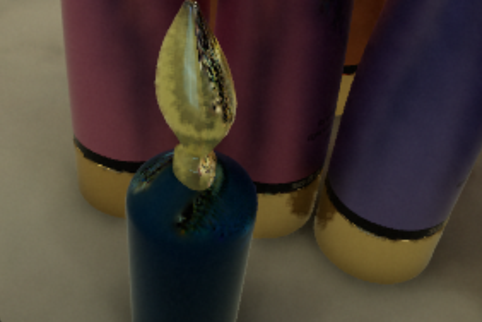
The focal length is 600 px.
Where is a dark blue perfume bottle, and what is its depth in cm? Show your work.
Position in the image: (168, 290)
Endpoints: (128, 256), (249, 256)
Span in pixels = 249 − 128 = 121 px
Real span ≈ 3.3 cm
Distance = focal length × real span ÷ span in pixels = 600 × 3.3 ÷ 121 = 16.4 cm
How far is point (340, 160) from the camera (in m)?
0.203
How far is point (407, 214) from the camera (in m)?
0.197
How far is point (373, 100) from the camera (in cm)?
17.7
